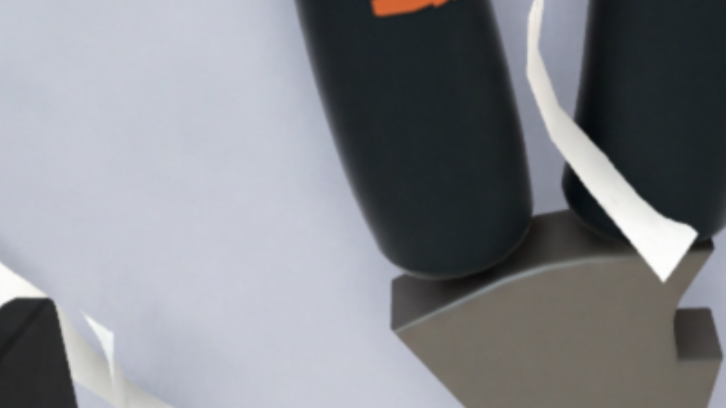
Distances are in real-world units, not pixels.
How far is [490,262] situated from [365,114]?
0.081ft

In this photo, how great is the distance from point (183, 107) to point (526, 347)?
1.98 inches

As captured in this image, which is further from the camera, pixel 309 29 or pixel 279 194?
pixel 279 194

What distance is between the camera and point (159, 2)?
168 mm

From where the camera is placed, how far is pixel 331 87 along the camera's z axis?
0.154 metres

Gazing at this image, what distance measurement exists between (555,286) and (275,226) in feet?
0.133

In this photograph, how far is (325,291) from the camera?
192mm

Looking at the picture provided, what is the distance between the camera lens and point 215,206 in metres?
0.185

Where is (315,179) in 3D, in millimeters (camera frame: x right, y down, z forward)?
(-6, -3, 181)

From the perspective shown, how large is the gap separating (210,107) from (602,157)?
0.049 m

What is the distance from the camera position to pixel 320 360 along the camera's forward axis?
0.653 feet

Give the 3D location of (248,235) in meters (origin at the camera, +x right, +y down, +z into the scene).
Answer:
(-0.015, 0.004, 0.187)

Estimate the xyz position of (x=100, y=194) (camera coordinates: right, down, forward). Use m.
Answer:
(-0.033, -0.001, 0.184)

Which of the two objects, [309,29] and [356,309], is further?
[356,309]

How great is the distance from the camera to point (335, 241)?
187mm

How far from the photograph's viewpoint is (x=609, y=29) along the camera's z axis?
0.151 metres

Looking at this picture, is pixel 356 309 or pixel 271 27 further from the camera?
pixel 356 309

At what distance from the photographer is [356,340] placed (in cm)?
19.7

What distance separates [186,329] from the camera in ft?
0.646

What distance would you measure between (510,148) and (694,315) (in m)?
0.036

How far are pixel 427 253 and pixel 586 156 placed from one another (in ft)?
0.071
